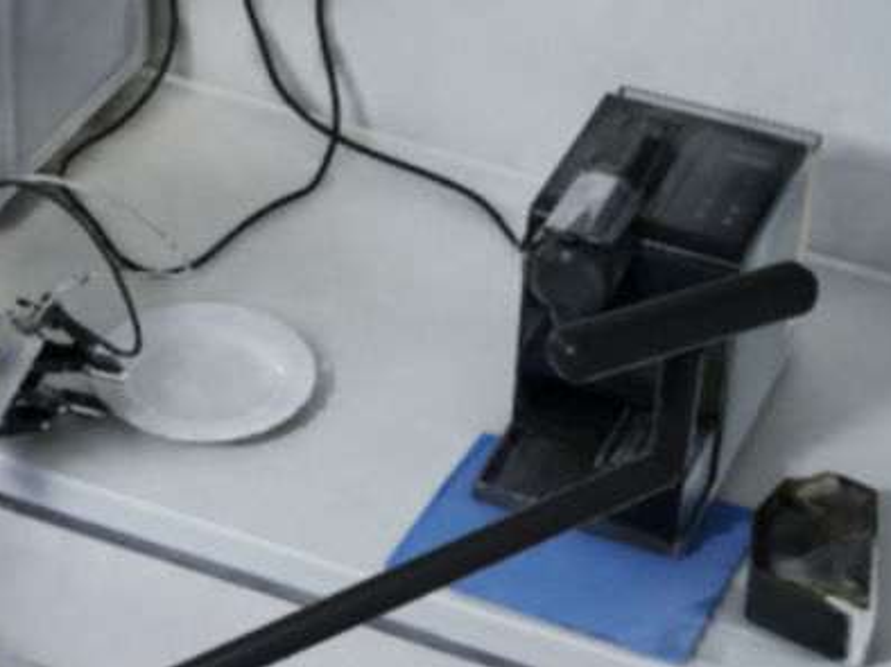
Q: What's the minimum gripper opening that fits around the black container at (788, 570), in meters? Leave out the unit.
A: 0.10
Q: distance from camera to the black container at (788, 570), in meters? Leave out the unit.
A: 2.43
